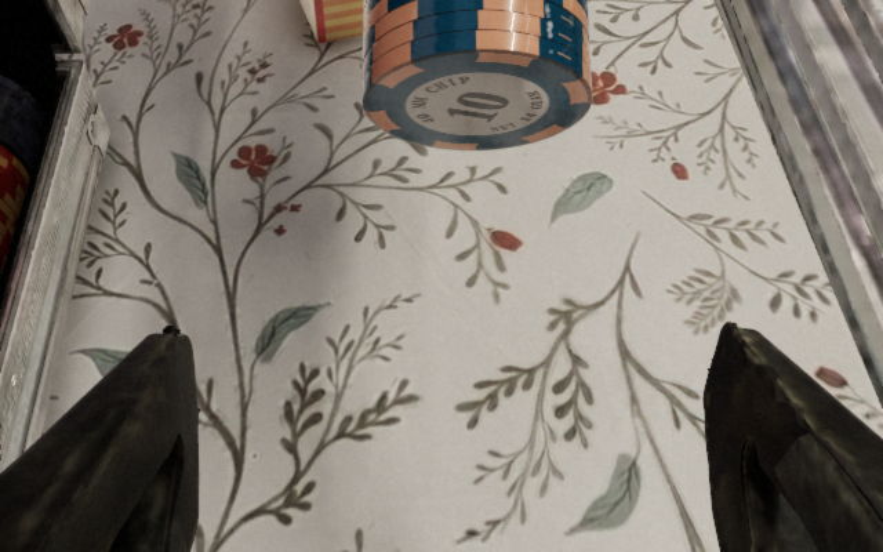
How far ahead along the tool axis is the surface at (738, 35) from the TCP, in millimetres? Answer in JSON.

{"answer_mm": 276}

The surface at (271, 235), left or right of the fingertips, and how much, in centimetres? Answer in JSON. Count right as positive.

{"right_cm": -6}

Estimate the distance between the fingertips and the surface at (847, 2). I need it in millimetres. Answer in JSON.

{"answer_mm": 342}

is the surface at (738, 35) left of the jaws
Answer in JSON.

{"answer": false}

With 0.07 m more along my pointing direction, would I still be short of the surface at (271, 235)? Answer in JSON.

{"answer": true}

